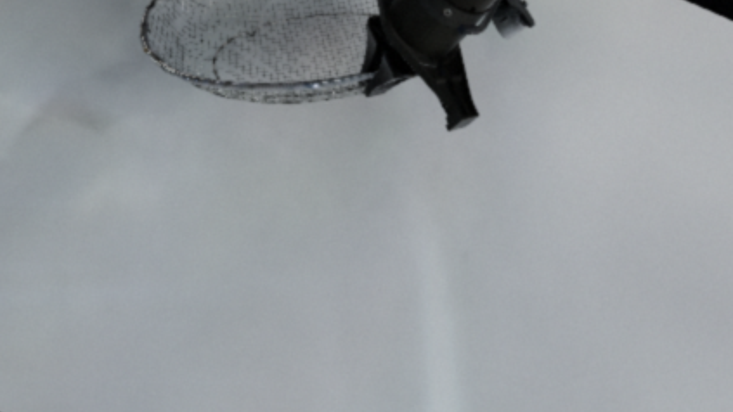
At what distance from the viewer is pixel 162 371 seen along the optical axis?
492 millimetres

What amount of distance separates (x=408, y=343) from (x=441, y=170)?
7.11 inches

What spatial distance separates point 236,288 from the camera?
20.18 inches

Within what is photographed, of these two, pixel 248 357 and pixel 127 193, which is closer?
pixel 248 357

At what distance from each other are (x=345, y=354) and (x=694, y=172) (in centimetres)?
43.3

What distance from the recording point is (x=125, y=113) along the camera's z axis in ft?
1.869

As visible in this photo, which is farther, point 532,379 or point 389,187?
point 389,187

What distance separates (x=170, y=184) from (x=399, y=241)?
0.235 m

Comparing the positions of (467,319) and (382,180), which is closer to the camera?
(467,319)

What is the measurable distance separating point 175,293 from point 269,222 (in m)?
0.104

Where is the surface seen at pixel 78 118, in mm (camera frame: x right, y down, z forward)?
(-290, -92, 568)

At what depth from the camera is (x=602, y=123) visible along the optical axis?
563mm

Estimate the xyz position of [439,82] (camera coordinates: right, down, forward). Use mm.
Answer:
(56, -93, 377)

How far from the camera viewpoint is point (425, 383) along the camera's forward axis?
0.483m

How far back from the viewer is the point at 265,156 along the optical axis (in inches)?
21.79

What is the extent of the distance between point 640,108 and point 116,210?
57.8 centimetres

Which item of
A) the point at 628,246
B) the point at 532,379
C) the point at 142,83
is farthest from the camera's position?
the point at 142,83

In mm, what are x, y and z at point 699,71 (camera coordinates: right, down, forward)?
(419, -168, 584)

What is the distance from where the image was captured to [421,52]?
374 mm

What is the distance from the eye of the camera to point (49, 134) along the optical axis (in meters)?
0.563

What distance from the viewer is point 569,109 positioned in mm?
569

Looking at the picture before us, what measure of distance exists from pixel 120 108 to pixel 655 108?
601 mm

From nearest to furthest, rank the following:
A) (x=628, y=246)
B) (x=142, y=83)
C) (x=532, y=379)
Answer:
1. (x=532, y=379)
2. (x=628, y=246)
3. (x=142, y=83)
